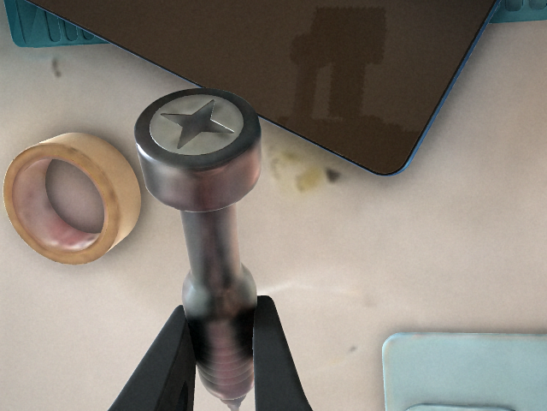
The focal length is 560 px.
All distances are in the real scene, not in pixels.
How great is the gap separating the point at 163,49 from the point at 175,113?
10.1 cm

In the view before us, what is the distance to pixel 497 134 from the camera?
176 mm

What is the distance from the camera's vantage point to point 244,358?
0.385 feet

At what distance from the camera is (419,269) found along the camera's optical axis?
197mm

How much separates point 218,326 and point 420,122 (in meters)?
0.10

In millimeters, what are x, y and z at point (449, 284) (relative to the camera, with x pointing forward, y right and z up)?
(196, 62, -28)

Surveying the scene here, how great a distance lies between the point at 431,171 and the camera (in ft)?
0.61

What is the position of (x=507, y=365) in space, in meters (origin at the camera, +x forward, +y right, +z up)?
(0.198, 0.083, -0.056)

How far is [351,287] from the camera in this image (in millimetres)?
205

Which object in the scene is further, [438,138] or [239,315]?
[438,138]

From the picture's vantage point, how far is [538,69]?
168mm

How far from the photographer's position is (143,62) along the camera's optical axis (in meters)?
0.20

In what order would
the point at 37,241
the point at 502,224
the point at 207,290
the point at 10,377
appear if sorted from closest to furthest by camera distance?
the point at 207,290 < the point at 502,224 < the point at 37,241 < the point at 10,377

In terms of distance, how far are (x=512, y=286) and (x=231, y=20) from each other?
12.7 cm

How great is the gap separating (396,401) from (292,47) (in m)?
0.14

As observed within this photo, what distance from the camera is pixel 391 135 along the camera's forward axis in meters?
0.17

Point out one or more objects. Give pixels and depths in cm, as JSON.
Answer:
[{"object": "beige tape roll", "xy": [104, 163], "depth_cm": 19.5}]

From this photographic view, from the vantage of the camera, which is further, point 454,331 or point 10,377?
point 10,377
